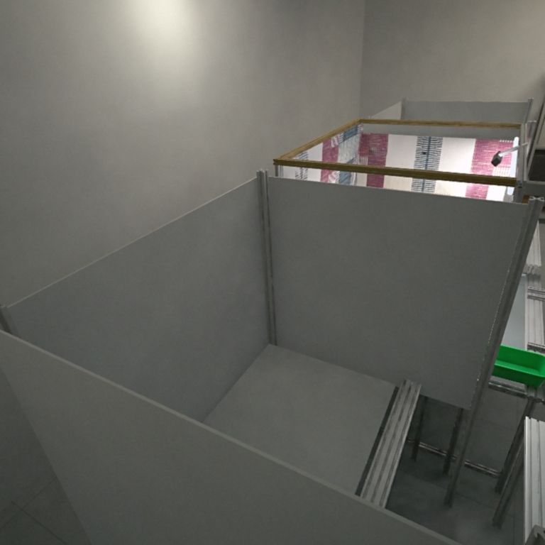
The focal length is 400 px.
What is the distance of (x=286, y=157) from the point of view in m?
1.947

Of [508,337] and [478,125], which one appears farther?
[478,125]

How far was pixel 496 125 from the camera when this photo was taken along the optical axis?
95.76 inches

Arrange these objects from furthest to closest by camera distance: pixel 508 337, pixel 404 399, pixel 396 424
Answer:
pixel 508 337, pixel 404 399, pixel 396 424

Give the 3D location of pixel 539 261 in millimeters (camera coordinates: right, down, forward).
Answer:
(1936, -80, 2869)

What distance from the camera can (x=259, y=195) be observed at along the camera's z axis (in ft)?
5.957

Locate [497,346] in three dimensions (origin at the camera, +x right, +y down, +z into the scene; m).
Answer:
(0.900, 0.297, 1.586)

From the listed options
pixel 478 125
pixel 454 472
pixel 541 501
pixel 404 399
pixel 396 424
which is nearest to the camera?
pixel 541 501

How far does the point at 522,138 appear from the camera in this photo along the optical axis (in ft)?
6.787

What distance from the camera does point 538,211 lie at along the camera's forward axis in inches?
51.28

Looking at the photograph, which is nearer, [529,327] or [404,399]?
[404,399]

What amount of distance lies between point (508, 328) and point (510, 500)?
0.869m

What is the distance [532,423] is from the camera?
1.677 metres

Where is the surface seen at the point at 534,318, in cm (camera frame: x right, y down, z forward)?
(153.4, 26.8, 231.6)

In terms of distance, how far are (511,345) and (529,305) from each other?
1.556 feet

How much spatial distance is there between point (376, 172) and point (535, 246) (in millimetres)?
2126

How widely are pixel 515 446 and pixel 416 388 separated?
635mm

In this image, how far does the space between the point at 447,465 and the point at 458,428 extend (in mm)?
331

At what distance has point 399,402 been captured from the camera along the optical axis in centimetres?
181.0

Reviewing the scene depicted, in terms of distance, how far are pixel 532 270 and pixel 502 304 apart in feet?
5.595

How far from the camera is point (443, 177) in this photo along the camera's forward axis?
1.578m

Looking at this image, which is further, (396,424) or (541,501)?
(396,424)

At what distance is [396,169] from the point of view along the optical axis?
5.400ft
